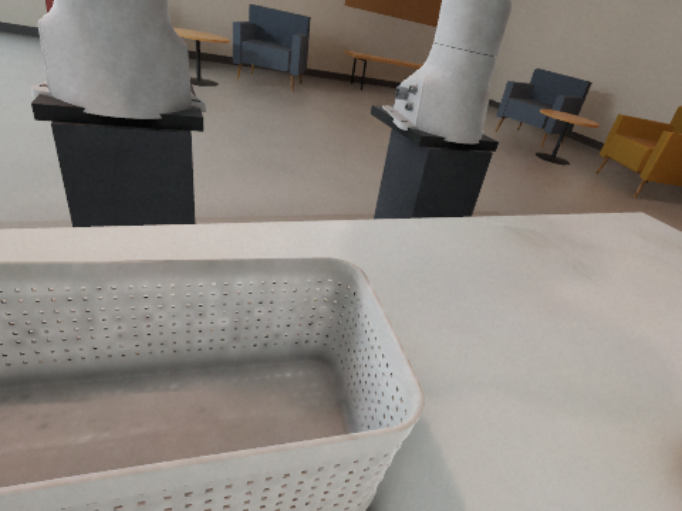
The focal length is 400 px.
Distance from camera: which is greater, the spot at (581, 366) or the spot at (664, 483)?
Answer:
Farther: the spot at (581, 366)
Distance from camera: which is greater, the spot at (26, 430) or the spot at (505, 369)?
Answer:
Farther: the spot at (505, 369)
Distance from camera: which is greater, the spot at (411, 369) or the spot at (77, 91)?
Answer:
Farther: the spot at (77, 91)
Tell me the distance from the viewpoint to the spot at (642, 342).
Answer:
Close to 275 millimeters.
